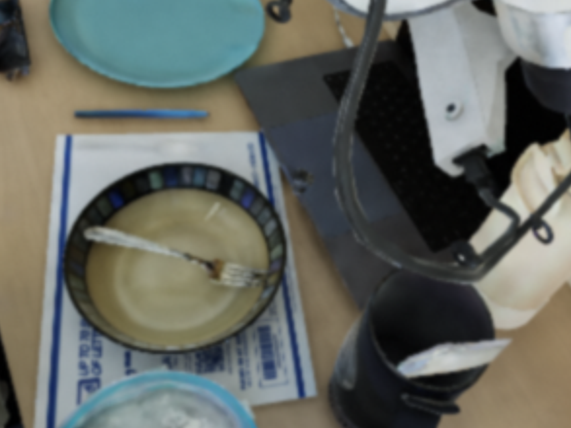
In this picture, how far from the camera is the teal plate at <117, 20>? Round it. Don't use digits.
eighty-seven centimetres
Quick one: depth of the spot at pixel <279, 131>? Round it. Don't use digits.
eighty centimetres
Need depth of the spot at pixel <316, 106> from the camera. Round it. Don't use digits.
eighty-three centimetres
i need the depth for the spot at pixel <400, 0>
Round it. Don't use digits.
thirty-two centimetres
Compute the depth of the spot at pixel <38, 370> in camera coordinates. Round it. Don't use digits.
sixty-four centimetres
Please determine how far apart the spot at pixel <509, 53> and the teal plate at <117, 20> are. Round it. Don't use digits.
sixty-three centimetres
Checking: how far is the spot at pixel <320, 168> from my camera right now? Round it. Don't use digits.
seventy-eight centimetres
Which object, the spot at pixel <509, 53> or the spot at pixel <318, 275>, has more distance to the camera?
the spot at pixel <318, 275>
